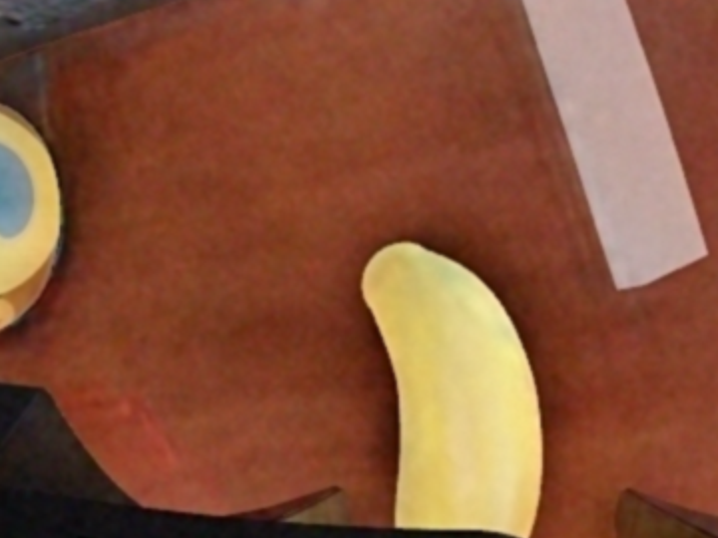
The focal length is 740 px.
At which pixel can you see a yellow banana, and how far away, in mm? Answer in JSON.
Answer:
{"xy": [495, 435], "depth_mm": 146}

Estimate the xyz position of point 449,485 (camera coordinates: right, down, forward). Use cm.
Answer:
(1.8, 4.5, 14.9)

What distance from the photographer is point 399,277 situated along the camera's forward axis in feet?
0.51

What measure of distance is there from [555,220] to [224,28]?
0.312ft

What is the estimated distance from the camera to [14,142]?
6.82 inches

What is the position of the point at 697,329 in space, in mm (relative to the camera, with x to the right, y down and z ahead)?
(79, 15, 162)

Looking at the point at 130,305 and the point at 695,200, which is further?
the point at 130,305

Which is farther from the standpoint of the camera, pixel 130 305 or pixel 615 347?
pixel 130 305

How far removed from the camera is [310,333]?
0.585ft

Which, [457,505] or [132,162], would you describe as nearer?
[457,505]

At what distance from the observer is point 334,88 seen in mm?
174

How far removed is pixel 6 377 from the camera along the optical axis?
0.20 metres

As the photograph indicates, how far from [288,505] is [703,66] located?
13.5 centimetres

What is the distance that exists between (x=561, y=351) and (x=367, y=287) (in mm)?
48

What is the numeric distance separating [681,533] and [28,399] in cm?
9.4

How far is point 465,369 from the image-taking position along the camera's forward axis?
0.15 m

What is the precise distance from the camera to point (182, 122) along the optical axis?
0.18 meters

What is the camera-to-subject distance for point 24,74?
0.19 m
